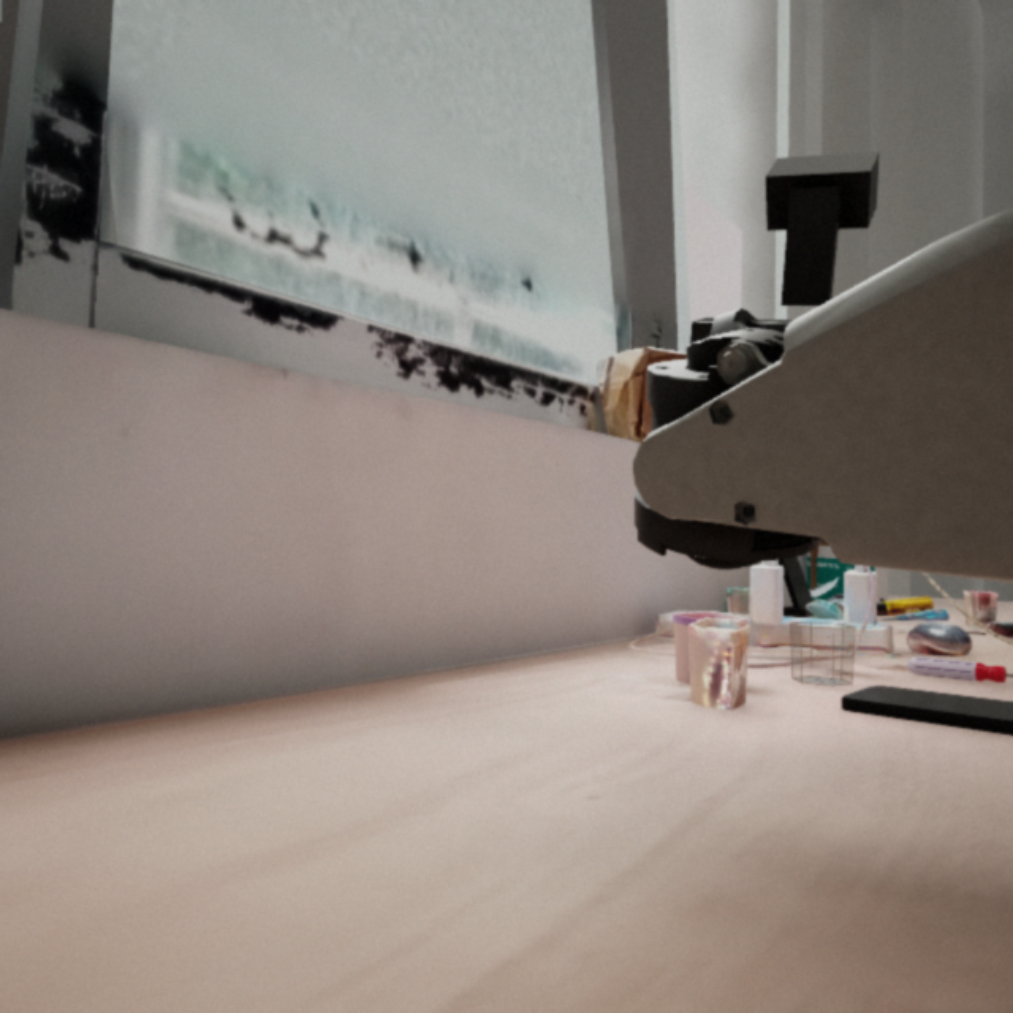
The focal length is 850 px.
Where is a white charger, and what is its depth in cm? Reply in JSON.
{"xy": [768, 607], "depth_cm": 84.8}
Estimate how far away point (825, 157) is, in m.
0.367
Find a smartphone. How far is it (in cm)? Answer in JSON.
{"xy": [1001, 720], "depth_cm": 47.9}
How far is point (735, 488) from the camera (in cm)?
24.6
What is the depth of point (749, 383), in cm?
23.6
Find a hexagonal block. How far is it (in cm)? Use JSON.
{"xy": [709, 684], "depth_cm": 53.5}
